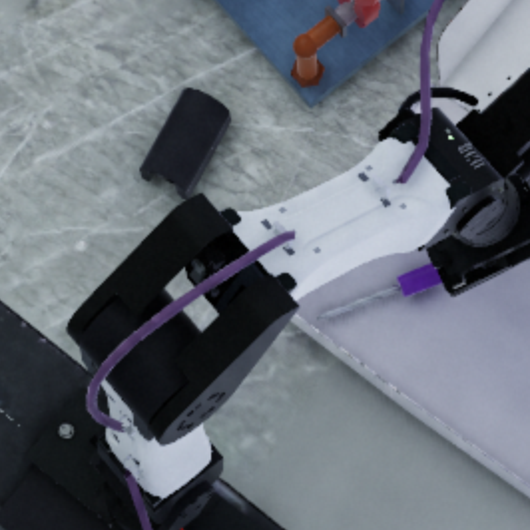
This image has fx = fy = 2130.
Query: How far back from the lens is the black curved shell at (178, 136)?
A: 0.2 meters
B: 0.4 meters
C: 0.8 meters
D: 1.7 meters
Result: D
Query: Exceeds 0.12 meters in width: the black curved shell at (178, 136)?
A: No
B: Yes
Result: A
